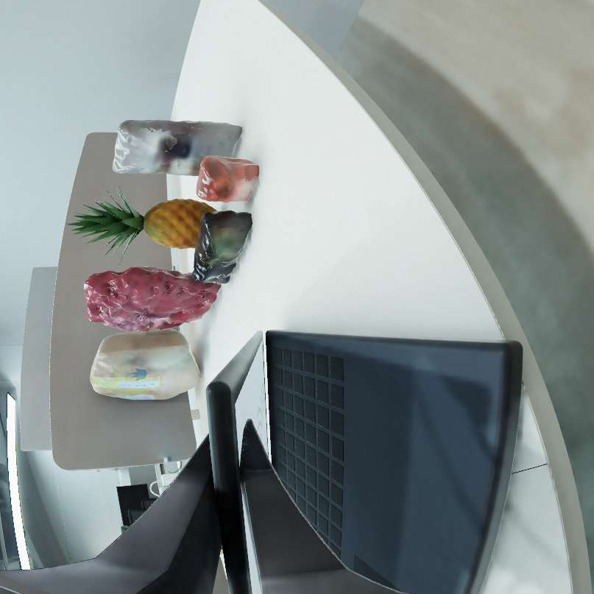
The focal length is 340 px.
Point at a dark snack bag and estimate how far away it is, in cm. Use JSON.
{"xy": [233, 230], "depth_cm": 38.9}
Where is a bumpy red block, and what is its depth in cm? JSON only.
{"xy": [107, 290], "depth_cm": 44.8}
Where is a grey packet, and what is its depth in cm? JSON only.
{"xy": [199, 142], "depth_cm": 40.8}
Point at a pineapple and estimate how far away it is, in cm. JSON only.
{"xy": [179, 219], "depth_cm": 45.0}
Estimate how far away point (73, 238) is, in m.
0.844
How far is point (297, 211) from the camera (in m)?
0.297
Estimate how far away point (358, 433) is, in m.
0.198
